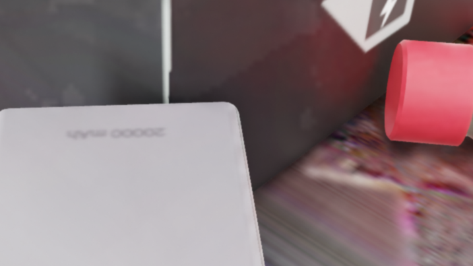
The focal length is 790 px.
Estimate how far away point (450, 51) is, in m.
0.21
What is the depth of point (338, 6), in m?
0.20
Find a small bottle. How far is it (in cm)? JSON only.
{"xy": [440, 104], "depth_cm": 20.8}
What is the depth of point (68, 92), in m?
0.20
